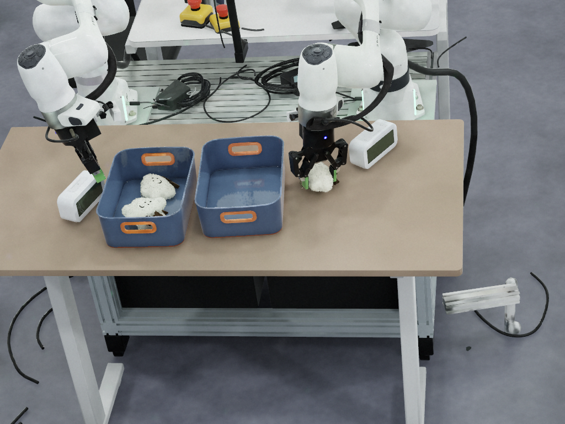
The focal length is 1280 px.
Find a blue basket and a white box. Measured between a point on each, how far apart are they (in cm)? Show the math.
Blue basket: pixel (246, 195), depth ~ 305.4 cm
White box: pixel (362, 146), depth ~ 307.2 cm
Difference across the image ~ 30.1 cm
Depth difference = 307.2 - 305.4 = 1.8 cm
Straight-line distance = sqrt(difference across the image**2 + depth difference**2) = sqrt(30.1**2 + 1.8**2) = 30.2 cm
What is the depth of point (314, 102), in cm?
287.5
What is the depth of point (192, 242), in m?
2.950
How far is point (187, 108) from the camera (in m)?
3.652
